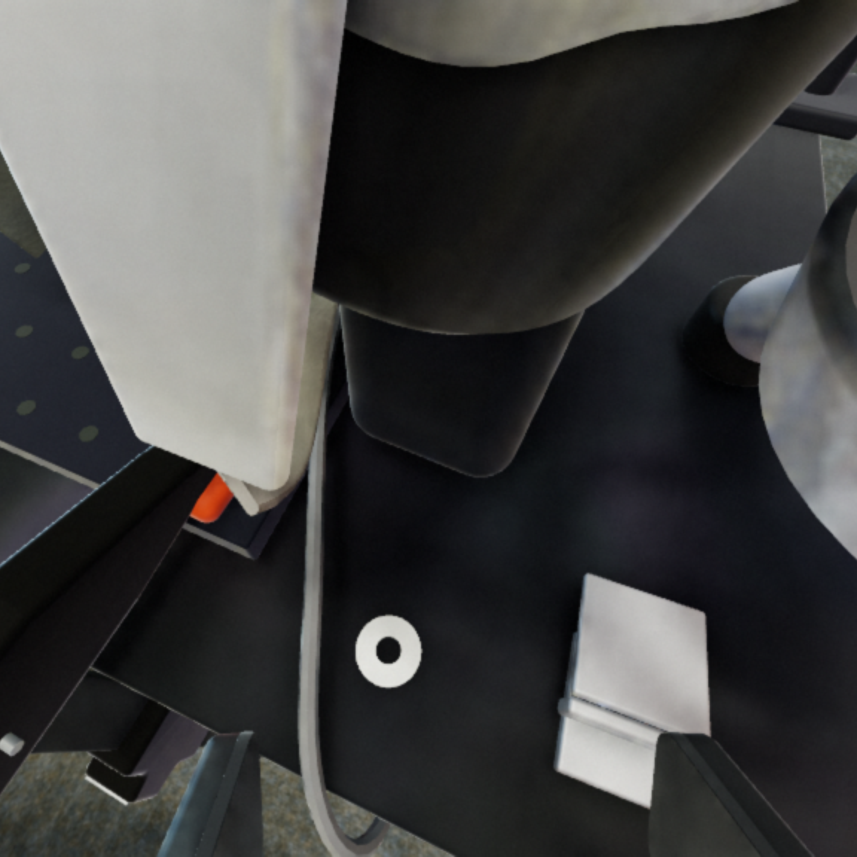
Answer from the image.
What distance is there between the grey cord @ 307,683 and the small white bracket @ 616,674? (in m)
About 0.076 m.
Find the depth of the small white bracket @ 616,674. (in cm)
It's about 12.0 cm away.
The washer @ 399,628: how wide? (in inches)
That'd be about 0.7 in.
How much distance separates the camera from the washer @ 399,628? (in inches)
Depth: 5.3 in.
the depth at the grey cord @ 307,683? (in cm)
Around 12.1 cm.
